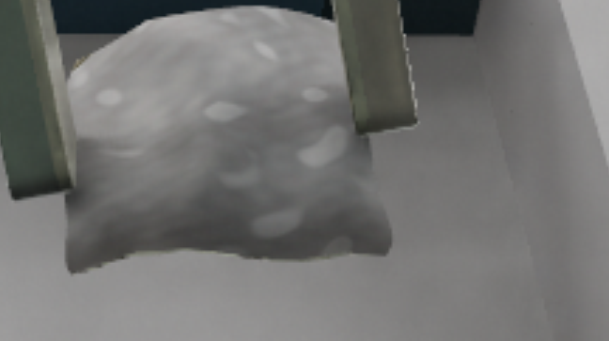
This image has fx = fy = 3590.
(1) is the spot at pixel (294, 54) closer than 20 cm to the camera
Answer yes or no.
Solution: no
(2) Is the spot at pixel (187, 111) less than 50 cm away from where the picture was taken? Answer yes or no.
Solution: yes
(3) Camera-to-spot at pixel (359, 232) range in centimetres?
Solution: 36.2 cm
